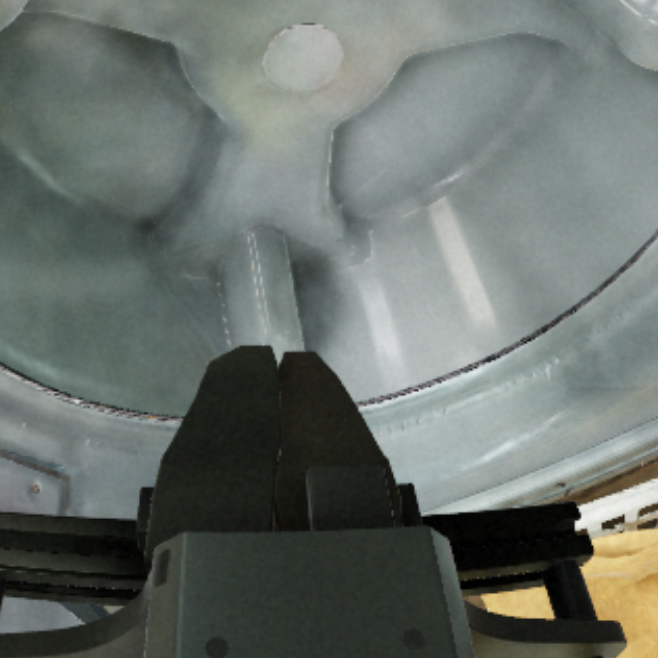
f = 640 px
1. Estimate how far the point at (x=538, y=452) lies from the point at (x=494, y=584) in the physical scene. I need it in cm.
17.1cm
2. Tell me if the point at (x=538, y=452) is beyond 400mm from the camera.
no
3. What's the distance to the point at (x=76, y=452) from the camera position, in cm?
20.6cm
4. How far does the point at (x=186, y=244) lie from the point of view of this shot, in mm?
256mm
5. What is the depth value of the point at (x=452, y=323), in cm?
25.9cm
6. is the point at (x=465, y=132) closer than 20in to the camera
yes
